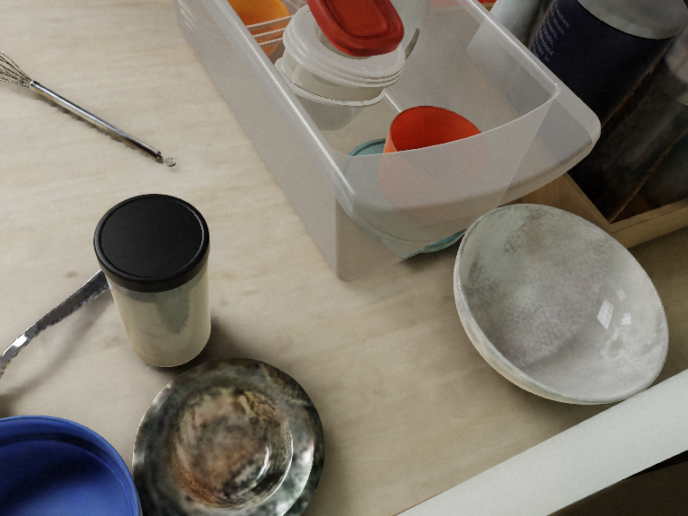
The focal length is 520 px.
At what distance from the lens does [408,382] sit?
0.331 m

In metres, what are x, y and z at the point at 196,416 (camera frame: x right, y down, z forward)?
(-0.080, 0.086, 0.282)

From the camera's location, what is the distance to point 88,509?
10.07 inches

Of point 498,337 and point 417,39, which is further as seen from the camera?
point 417,39

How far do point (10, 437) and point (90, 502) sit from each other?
5.0 centimetres

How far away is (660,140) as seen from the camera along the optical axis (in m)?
0.358

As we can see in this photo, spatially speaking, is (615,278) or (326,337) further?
(615,278)

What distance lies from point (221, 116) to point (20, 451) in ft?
0.912

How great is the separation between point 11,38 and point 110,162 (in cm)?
15.9

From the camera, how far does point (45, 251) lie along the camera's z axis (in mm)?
331

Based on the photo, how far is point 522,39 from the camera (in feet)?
1.473

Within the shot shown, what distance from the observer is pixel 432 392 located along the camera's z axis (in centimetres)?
33.1

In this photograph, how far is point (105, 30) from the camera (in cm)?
45.5

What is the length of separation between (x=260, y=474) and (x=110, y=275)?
136 millimetres

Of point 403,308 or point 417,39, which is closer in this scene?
point 403,308

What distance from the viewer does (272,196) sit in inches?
15.41

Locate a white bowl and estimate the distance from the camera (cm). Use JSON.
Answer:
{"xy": [577, 336], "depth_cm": 36.5}

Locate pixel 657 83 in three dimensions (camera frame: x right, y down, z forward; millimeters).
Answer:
(205, -115, 341)
